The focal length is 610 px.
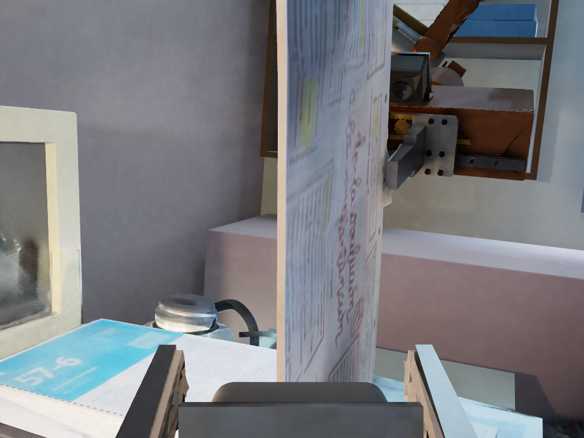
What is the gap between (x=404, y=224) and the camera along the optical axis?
209.4 cm

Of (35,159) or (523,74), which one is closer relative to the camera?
(35,159)

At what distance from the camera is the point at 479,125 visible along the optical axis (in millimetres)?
378

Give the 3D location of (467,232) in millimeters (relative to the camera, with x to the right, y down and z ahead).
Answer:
(588, 45, 2024)

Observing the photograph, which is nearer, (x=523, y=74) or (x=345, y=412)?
(x=345, y=412)

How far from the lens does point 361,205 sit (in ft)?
0.966

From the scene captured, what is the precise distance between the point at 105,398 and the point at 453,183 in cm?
168.4

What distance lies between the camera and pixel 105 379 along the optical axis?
1.827 ft

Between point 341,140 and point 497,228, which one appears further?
point 497,228

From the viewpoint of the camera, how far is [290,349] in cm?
22.5

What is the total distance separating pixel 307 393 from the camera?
7.8cm

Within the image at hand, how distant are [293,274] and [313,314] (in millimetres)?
39

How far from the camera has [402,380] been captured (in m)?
1.171

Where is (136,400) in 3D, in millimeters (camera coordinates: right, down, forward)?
(-36, 42, 139)

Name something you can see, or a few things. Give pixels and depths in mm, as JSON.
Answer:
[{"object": "container", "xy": [221, 304], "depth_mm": 847}]

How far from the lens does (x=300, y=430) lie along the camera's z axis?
0.219 ft

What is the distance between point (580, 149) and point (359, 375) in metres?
1.797

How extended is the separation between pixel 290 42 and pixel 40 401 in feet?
1.449
